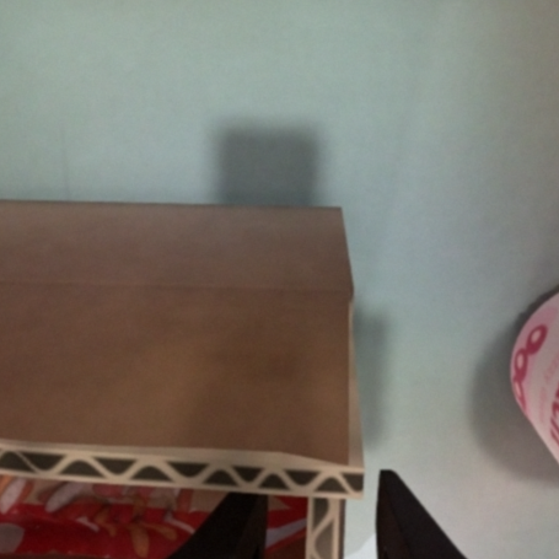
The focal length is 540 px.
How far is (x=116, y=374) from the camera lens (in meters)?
0.068

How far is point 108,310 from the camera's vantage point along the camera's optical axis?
0.091 meters

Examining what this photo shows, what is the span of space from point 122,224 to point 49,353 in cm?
11.0

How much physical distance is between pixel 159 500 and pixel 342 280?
95 mm

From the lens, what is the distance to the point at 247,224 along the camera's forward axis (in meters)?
0.183

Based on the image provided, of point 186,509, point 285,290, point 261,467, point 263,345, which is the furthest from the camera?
point 186,509

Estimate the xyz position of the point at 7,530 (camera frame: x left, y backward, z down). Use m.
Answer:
(0.082, -0.167, 0.076)

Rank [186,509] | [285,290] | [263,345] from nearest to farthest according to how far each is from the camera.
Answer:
[263,345]
[285,290]
[186,509]

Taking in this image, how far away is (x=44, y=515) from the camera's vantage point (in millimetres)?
159

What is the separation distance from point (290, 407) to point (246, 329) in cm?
2.2

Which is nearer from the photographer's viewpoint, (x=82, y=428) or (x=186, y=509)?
(x=82, y=428)

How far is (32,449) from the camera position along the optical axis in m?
0.054

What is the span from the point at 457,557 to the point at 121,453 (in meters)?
0.048

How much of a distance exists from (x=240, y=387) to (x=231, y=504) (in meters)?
0.032

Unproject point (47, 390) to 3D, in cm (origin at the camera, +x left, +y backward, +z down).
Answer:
(2.7, -6.4, 1.3)

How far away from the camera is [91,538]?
6.43 inches

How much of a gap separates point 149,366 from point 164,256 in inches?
2.46

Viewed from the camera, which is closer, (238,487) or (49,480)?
(238,487)

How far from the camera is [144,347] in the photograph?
0.249 feet

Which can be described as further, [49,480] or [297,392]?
[49,480]

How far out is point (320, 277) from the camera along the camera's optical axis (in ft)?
0.360

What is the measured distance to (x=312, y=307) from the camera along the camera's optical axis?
0.299ft

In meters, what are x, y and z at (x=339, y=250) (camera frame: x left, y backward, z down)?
(-0.016, -0.139, -0.008)
